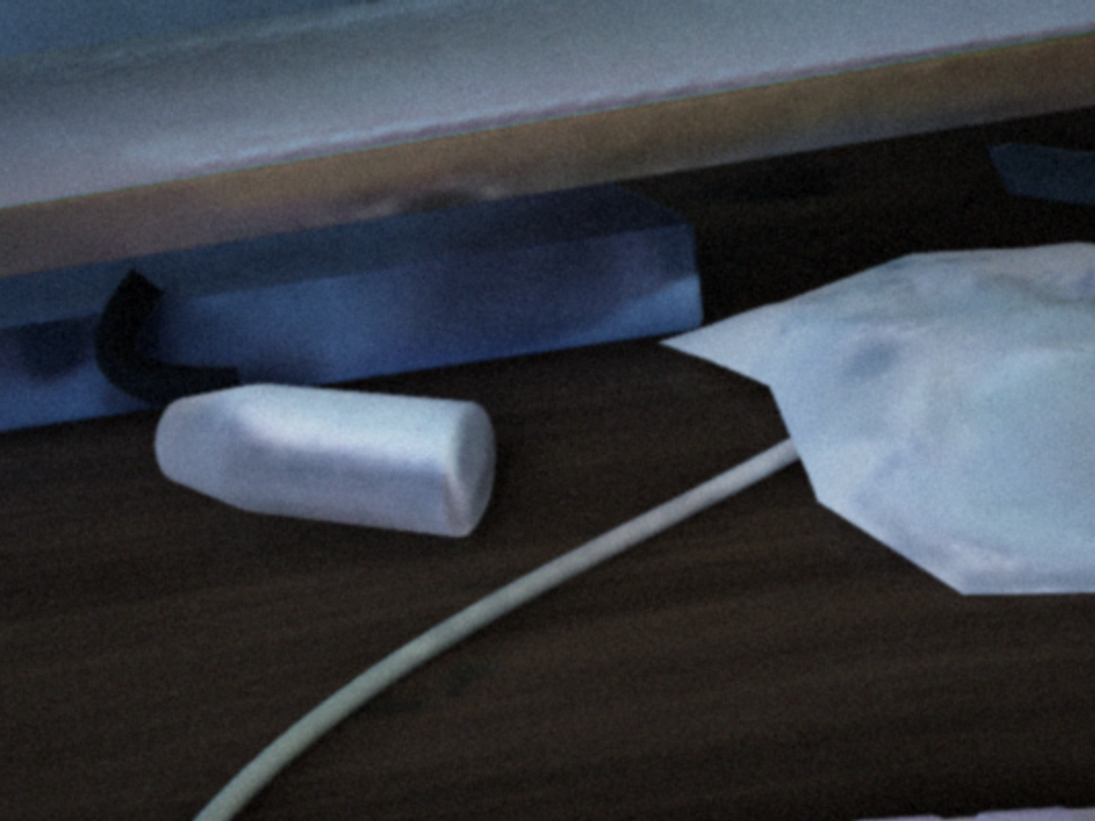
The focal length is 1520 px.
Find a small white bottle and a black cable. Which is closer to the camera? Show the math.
Small white bottle: pixel (245, 455), depth ≈ 31.4 cm
Black cable: pixel (118, 344), depth ≈ 34.6 cm
Depths: 31.4 < 34.6
Closer: small white bottle
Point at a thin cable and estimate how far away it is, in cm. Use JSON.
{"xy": [742, 478], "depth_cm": 30.8}
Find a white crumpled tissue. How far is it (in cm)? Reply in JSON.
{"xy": [966, 389], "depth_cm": 29.8}
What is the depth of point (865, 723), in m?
0.256
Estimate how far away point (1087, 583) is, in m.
0.272
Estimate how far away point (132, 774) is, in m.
0.274
